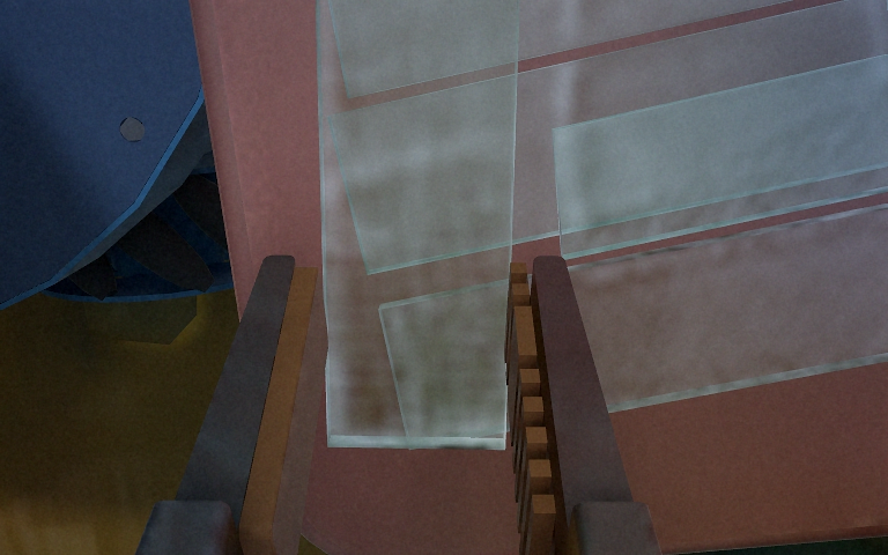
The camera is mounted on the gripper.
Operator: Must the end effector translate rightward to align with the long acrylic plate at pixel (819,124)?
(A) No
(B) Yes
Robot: B
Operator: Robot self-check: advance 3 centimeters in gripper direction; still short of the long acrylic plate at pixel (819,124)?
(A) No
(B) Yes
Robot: B
